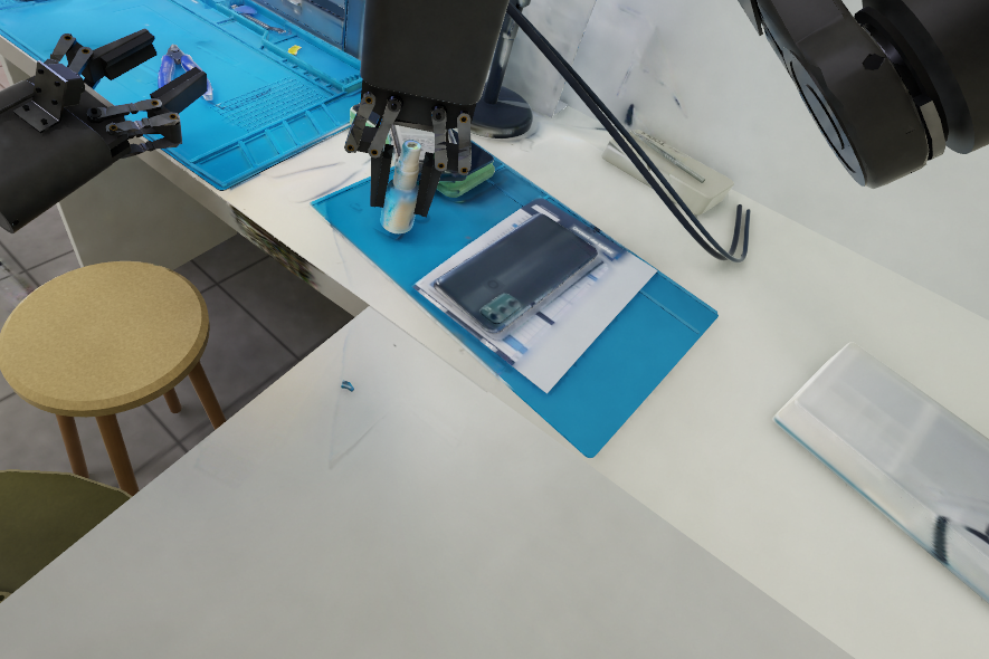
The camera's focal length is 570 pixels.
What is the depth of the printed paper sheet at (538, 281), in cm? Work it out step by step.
Actual span: about 14.7 cm
Opposite edges: (480, 235), (601, 332)
Span in pixels = sqrt((601 - 480)^2 + (332 - 235)^2) = 155 px
Depth = focal length * actual span / span in pixels = 570 * 14.7 / 155 = 54.1 cm
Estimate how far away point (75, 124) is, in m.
0.448
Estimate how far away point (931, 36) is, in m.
0.173
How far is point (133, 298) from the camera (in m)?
0.806
